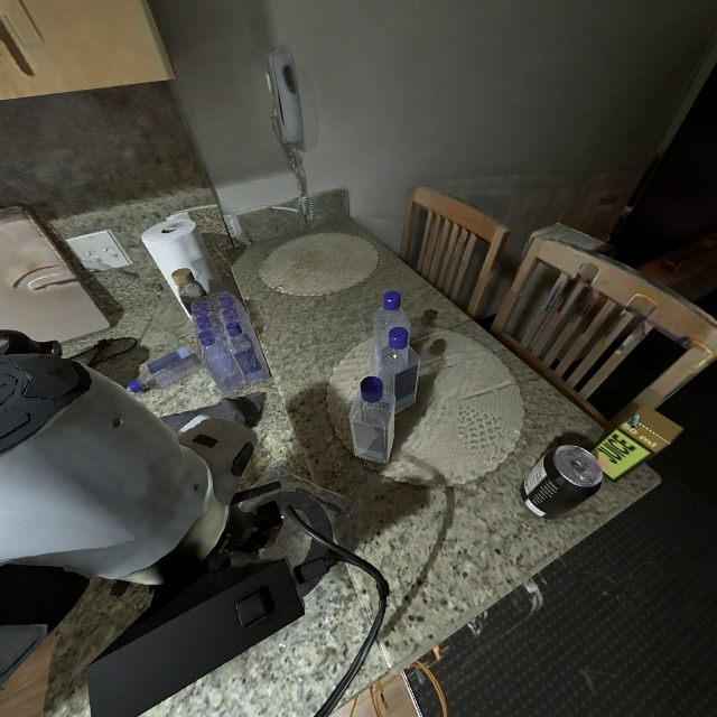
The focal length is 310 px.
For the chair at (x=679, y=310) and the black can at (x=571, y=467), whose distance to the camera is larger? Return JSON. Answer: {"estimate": "chair"}
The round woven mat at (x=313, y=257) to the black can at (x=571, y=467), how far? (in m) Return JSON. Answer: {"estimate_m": 0.894}
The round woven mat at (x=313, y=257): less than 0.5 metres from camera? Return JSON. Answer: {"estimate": false}
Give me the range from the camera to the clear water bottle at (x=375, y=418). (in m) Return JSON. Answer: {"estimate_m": 0.426}
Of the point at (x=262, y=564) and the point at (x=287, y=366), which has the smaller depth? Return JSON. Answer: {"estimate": "point at (x=262, y=564)"}
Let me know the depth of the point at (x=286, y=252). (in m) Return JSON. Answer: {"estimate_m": 1.049}
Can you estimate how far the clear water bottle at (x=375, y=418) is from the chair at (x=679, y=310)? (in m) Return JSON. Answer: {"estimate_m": 0.672}
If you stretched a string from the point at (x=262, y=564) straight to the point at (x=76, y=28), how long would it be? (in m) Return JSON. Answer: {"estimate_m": 0.824}
